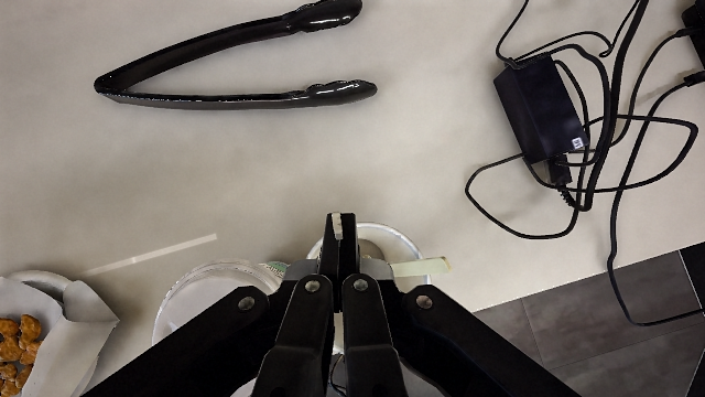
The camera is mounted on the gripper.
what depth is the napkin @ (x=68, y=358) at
241 mm
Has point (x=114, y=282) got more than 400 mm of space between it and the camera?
no
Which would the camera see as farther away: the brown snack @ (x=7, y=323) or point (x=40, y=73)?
point (x=40, y=73)
